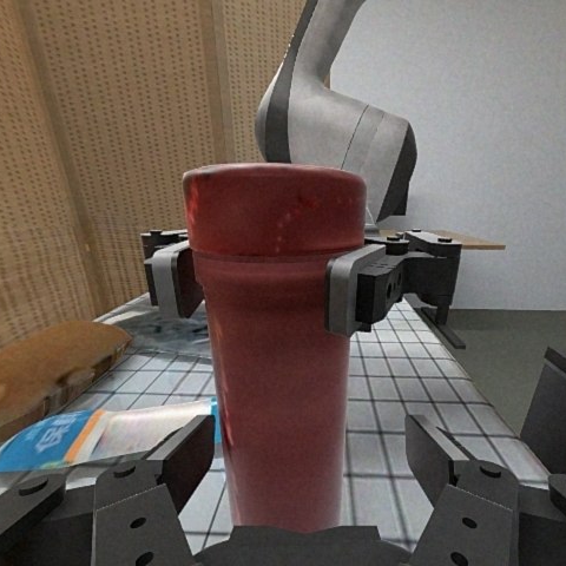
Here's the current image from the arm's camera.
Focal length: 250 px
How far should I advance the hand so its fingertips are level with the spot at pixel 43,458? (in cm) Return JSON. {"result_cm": 11.8}
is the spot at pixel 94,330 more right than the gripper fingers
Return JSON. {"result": false}
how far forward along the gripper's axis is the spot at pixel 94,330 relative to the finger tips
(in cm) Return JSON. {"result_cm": 22.3}
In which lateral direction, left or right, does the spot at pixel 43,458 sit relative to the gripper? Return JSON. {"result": "left"}
